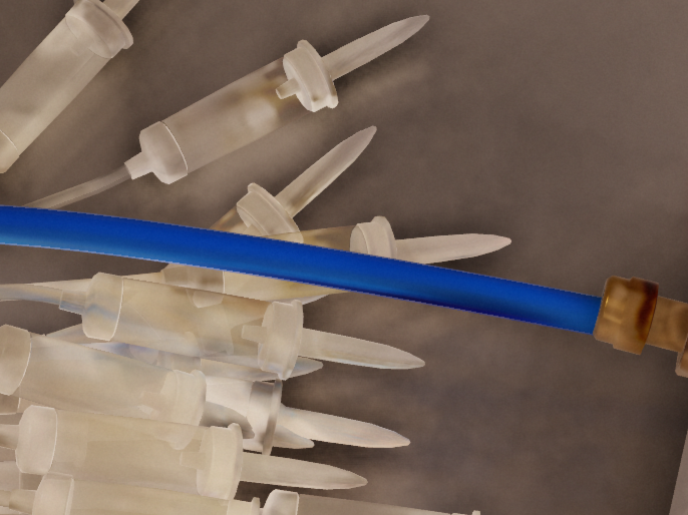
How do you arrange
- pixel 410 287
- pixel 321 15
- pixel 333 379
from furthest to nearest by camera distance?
pixel 321 15 → pixel 333 379 → pixel 410 287

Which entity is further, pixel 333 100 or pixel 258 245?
pixel 333 100

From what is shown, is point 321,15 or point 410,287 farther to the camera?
point 321,15

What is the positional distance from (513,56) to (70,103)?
0.353 feet

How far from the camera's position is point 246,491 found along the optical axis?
537mm

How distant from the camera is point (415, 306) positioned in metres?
0.56

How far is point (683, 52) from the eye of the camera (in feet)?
1.92

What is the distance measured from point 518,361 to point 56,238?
0.377 ft

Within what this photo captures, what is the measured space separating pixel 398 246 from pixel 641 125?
77mm

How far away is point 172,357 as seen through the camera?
0.52 m

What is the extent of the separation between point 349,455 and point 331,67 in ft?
0.30

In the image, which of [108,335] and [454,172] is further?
[454,172]

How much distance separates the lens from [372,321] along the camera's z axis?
0.56m

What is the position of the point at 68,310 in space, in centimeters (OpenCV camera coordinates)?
(-5.9, 1.1, 51.3)

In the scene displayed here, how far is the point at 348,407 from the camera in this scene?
546 millimetres

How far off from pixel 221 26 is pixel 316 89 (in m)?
0.04

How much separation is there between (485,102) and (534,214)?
1.23 inches

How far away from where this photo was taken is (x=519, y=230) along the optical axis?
565mm

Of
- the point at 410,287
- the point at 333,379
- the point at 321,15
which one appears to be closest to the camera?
the point at 410,287

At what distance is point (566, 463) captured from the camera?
0.54 meters

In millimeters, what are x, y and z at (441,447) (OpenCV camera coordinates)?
(22, 43, 543)

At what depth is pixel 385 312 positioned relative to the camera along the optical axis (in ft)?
1.82

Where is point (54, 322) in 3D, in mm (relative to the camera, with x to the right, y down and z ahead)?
(-66, 15, 551)
